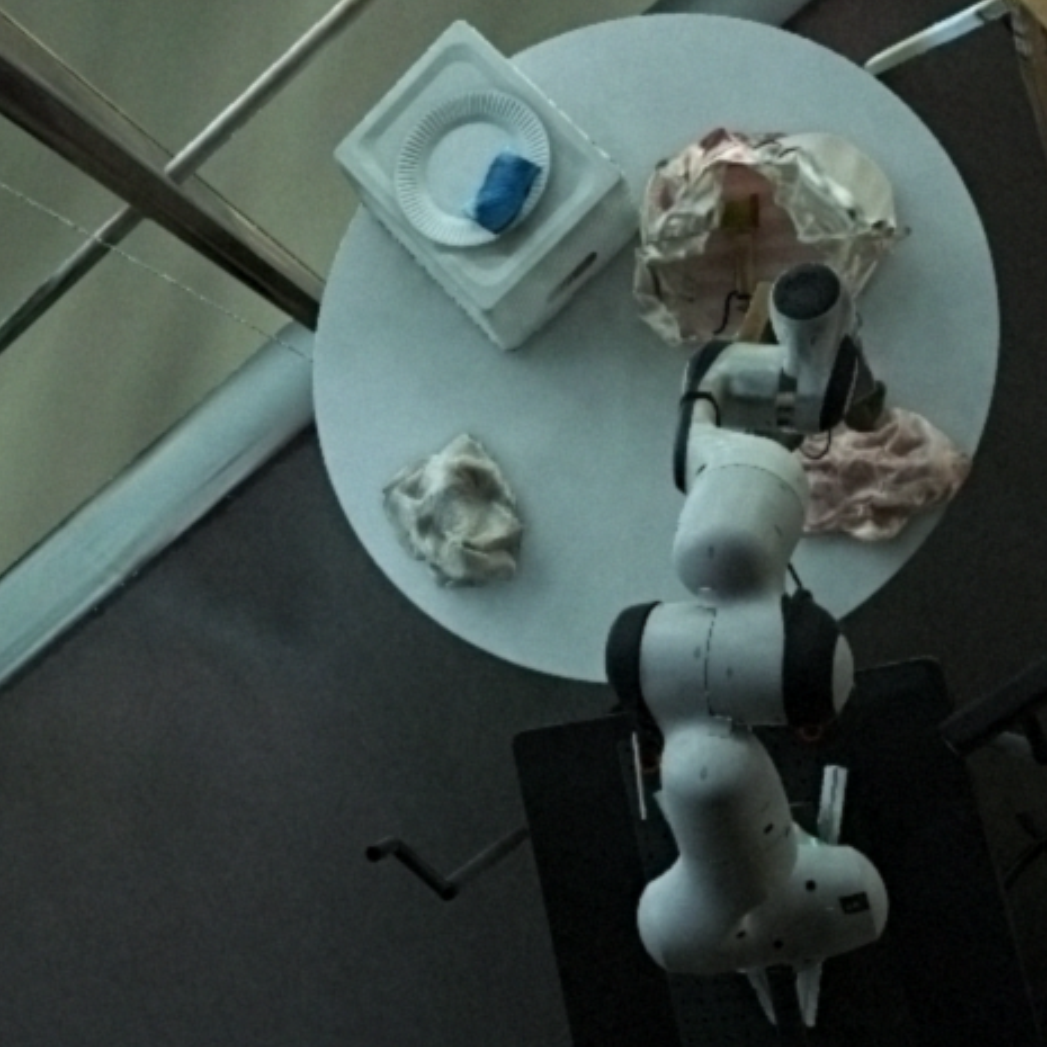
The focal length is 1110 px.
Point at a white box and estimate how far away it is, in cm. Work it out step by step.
Pixel: (525, 287)
Edges: (391, 90), (585, 283)
Apparent span = √((585 − 391)² + (283 − 90)²) = 274 px
True span ≈ 39.8 cm
Distance = focal length × true span / apparent span = 1110 × 39.8 / 274 = 161.2 cm
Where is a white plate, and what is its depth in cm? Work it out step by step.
Pixel: (455, 131)
Edges: (471, 90), (471, 244)
Apparent span = 244 − 90 = 154 px
True span ≈ 22.3 cm
Distance = focal length × true span / apparent span = 1110 × 22.3 / 154 = 160.7 cm
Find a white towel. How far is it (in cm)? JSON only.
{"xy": [458, 532], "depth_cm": 164.4}
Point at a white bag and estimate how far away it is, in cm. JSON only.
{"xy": [791, 181], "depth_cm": 148.3}
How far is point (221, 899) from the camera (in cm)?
259.2
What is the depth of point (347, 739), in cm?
252.7
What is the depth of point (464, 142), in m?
1.583
